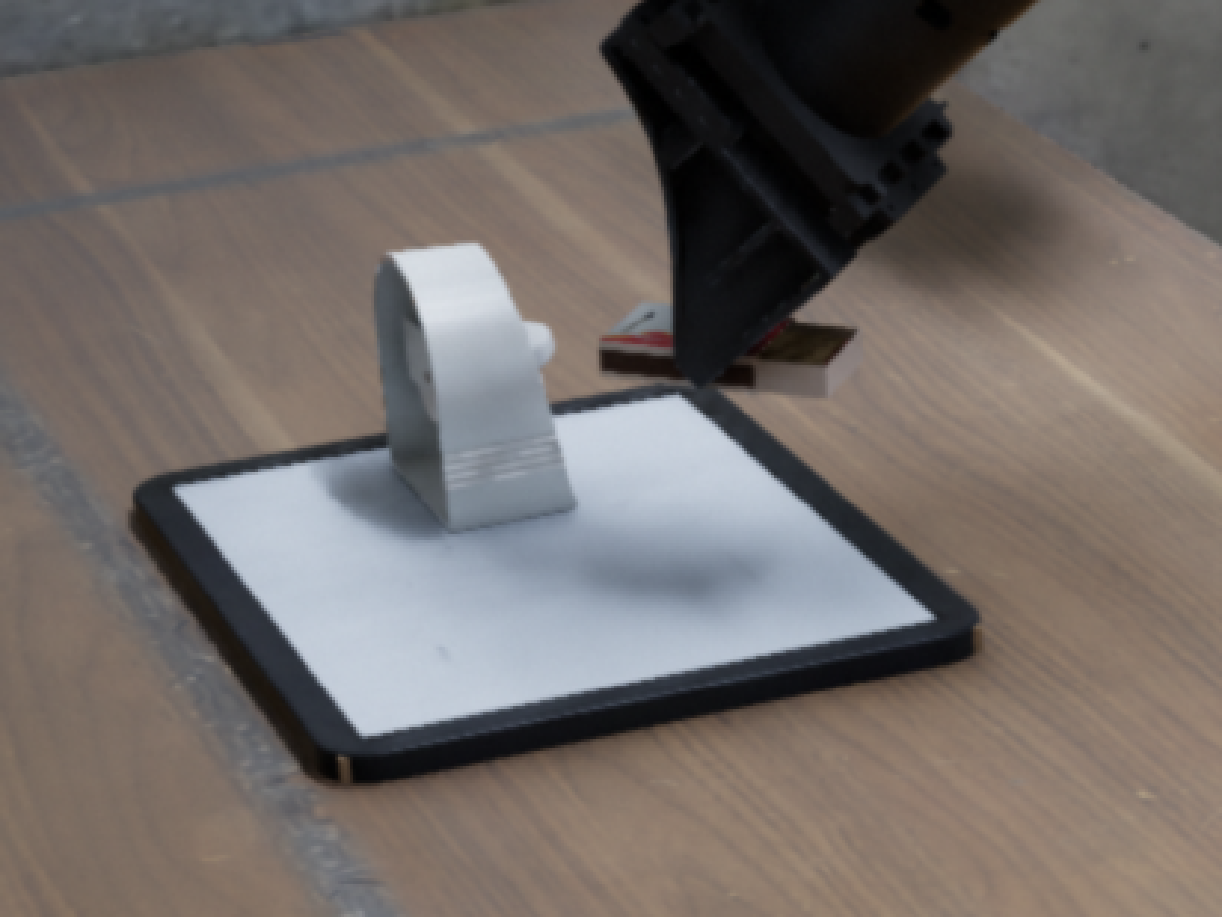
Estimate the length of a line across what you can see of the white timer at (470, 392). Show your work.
Real size ≈ 9.5 cm
Endpoints: (448, 246), (490, 524)
Size in pixels = √((490 - 448)² + (524 - 246)²) = 281 px
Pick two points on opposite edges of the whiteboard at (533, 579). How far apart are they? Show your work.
Real size ≈ 21.9 cm
Endpoints: (219, 637), (868, 519)
Size in pixels = √((868 - 219)² + (637 - 519)²) = 660 px
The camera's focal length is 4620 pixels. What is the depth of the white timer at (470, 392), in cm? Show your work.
Distance = focal length · real size / size in pixels = 4620 · 9.5 / 281 = 156.2 cm
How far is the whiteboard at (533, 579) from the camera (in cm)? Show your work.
Distance = focal length · real size / size in pixels = 4620 · 21.9 / 660 = 153.3 cm
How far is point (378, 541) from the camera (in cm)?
155.5
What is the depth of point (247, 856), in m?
1.345
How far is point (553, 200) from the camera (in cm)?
195.7
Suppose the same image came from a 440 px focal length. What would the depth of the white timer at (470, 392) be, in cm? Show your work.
Distance = focal length · real size / size in pixels = 440 · 9.5 / 281 = 14.9 cm
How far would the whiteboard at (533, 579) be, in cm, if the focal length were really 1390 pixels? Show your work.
Distance = focal length · real size / size in pixels = 1390 · 21.9 / 660 = 46.1 cm
